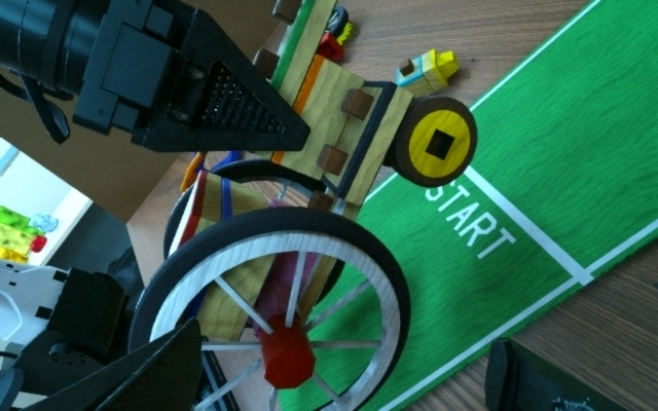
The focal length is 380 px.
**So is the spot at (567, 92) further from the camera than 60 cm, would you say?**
no

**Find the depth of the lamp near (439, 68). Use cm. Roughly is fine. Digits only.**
41

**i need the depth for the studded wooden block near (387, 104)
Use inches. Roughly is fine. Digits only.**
7

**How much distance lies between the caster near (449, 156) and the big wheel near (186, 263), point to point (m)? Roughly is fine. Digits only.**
0.15

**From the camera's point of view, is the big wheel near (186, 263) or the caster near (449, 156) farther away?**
caster

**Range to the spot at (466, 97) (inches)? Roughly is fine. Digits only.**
16

